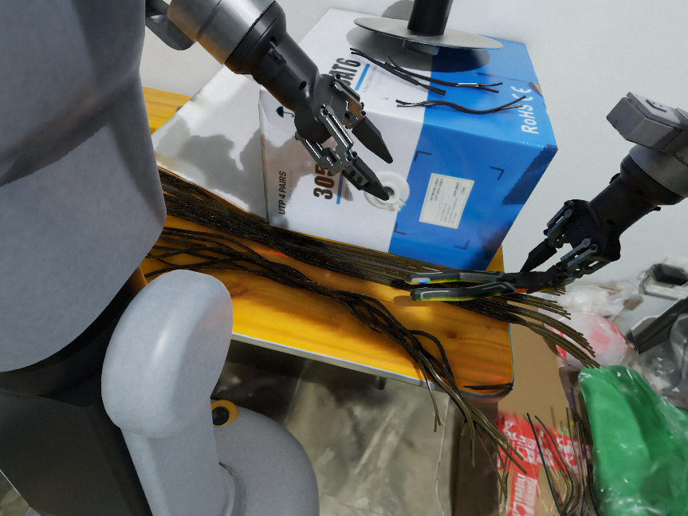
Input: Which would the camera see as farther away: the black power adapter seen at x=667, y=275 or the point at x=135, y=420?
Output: black power adapter seen at x=667, y=275
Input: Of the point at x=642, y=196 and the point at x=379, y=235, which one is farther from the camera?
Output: point at x=379, y=235
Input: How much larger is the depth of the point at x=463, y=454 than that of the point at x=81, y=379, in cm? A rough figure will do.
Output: 75
